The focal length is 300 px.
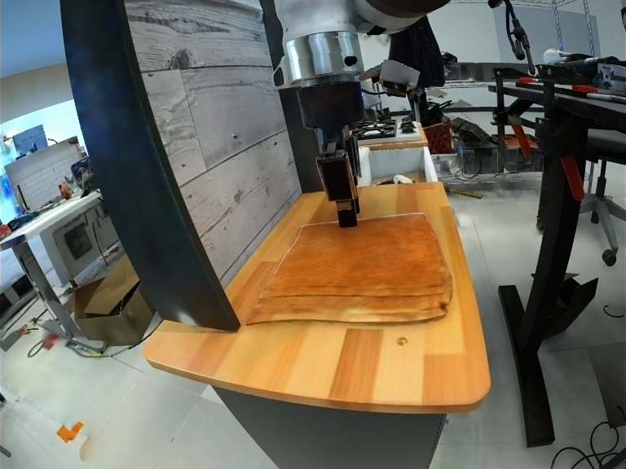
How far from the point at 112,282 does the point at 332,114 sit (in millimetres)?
1339

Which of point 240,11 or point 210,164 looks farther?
point 240,11

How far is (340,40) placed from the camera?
269 mm

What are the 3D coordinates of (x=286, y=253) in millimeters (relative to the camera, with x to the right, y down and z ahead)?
(-30, 22, 344)

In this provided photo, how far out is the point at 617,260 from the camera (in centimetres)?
86.5

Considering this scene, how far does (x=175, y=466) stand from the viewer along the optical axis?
0.602 meters

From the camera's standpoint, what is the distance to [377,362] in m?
0.196

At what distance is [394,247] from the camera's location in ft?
1.014

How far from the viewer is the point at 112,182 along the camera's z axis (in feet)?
0.681

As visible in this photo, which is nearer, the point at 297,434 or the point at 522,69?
the point at 297,434

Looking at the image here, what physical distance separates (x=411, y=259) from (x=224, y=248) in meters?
0.195

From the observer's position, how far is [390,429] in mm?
266

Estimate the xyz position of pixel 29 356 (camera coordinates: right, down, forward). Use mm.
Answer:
(-1552, 668, 1048)

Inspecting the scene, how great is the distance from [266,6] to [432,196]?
0.405 metres

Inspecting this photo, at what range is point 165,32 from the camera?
22.5 centimetres

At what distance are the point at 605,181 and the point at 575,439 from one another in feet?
3.977

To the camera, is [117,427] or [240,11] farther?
[117,427]
